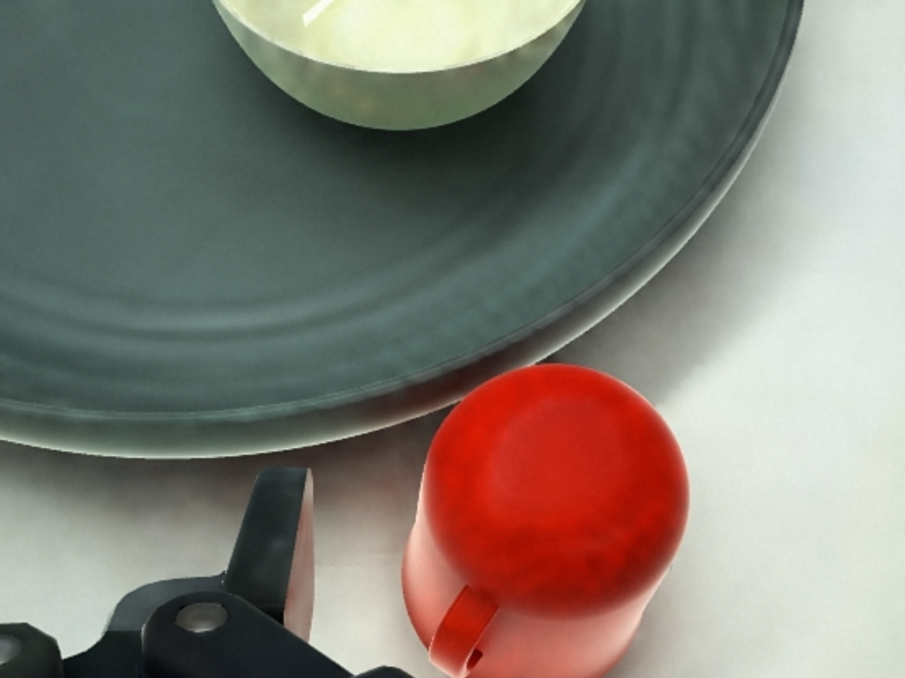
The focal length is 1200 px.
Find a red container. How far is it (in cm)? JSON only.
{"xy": [538, 476], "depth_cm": 16.8}
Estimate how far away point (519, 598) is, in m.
0.17
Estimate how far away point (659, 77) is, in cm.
26.5
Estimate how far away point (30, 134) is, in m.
0.26
